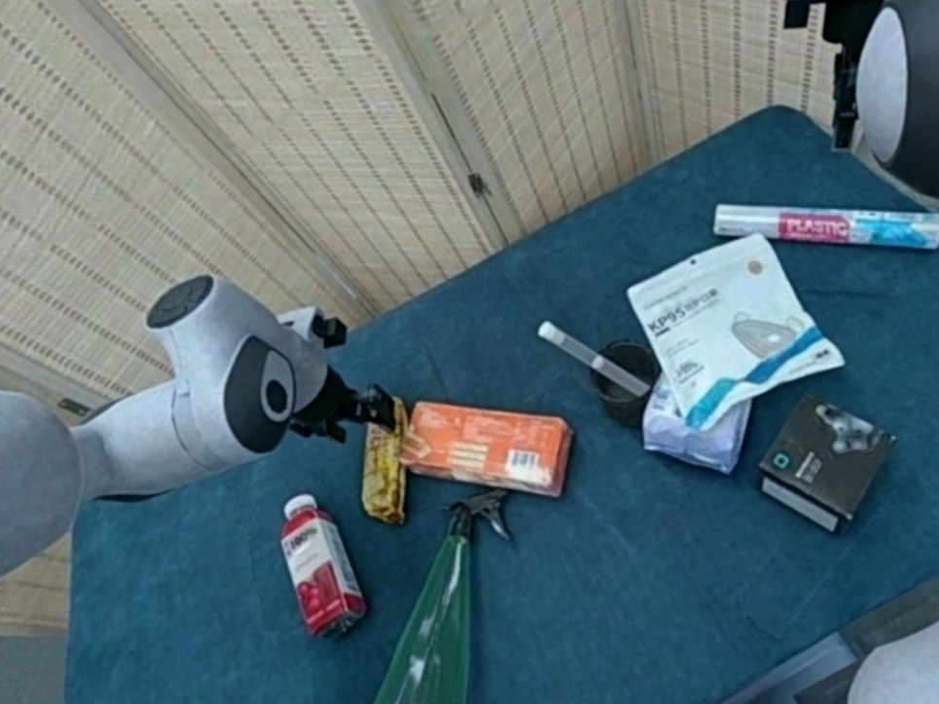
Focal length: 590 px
What gripper opening do I need for the orange box at (533, 466)? No need to be exact. 10 centimeters
Where along the depth axis is the plastic wrap roll at (752, 223), counting from the camera? No need to be exact. 87 centimeters
Estimate the actual length of the orange box at (533, 466). No need to be exact. 23 centimeters
